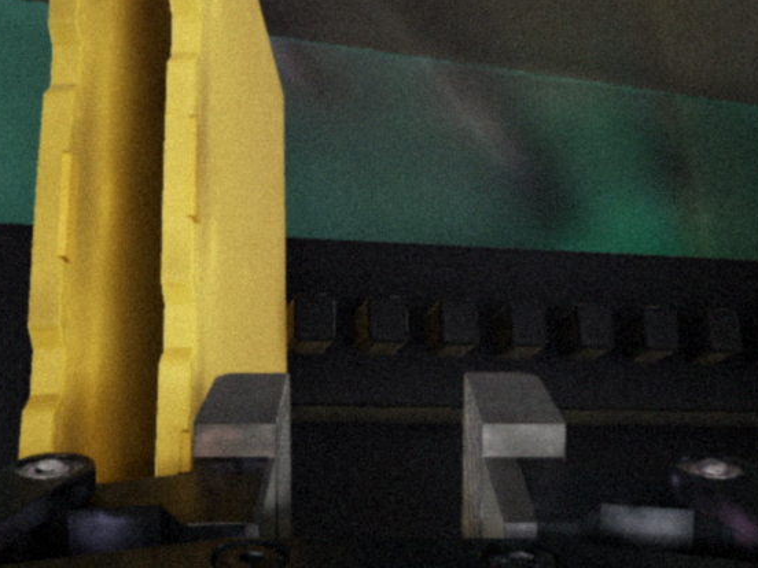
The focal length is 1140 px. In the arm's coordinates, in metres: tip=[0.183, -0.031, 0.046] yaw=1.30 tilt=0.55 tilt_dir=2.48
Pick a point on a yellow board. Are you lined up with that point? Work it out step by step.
Yellow board: at (225, 321)
Spot straight below the gripper: (258, 534)
Offset right in the image ≈ -0.011 m
Offset up in the image ≈ 0.028 m
Image right, in the arm's axes = (cos(yaw), sin(yaw)) = (cos(1.30), sin(1.30)) = (0.267, 0.964)
Image up, in the arm's axes = (-sin(yaw), cos(yaw)) = (-0.964, 0.267)
Move = offset right × image right + offset up × image up = -0.011 × (0.267, 0.964) + 0.028 × (-0.964, 0.267) = (-0.030, -0.003) m
Target = tip + move = (0.183, -0.031) + (-0.030, -0.003) = (0.153, -0.034) m
Distance to move = √((-0.030)² + (-0.003)²) = 0.030 m
Lined up (within 0.02 m)? 0.030 ≥ 0.02, so no
